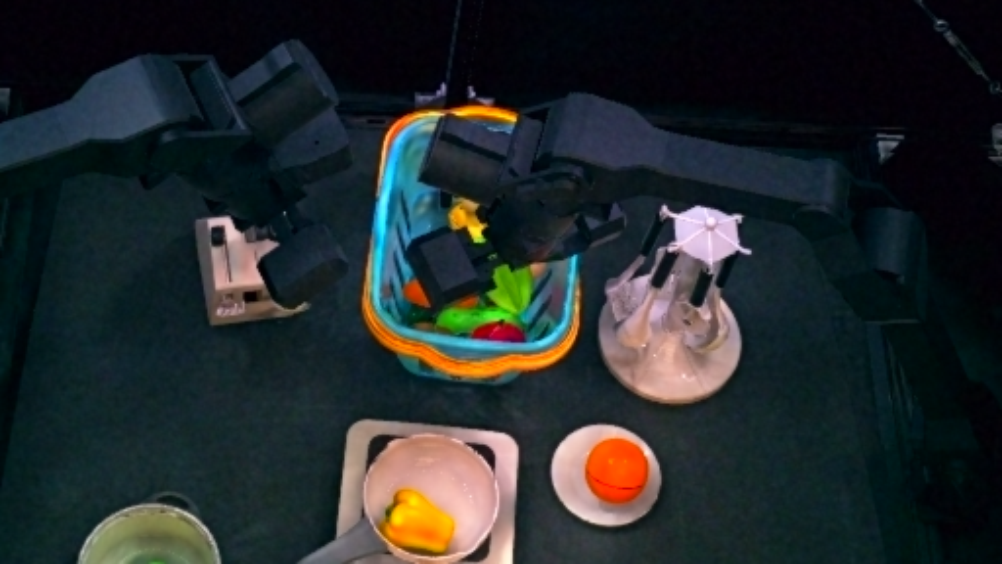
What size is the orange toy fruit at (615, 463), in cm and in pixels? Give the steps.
Real span ≈ 5.4 cm
Edge pixels: (587, 463), (647, 463)
Span in pixels = 647 - 587 = 60 px
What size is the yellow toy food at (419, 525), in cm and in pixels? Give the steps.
Real span ≈ 5.9 cm
Edge pixels: (386, 509), (449, 540)
Span in pixels = √((449 - 386)² + (540 - 509)²) = 70 px
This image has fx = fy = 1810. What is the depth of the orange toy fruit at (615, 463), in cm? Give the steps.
Depth = focal length · real span / span in pixels = 1810 · 5.4 / 60 = 162.9 cm
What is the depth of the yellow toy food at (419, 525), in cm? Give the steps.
Depth = focal length · real span / span in pixels = 1810 · 5.9 / 70 = 152.6 cm
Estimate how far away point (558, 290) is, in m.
1.635
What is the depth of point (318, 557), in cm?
150.9
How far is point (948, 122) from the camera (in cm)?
189.0
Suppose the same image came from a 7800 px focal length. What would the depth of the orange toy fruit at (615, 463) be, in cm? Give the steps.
Depth = focal length · real span / span in pixels = 7800 · 5.4 / 60 = 702.0 cm
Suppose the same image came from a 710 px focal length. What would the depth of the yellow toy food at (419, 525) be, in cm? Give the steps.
Depth = focal length · real span / span in pixels = 710 · 5.9 / 70 = 59.8 cm
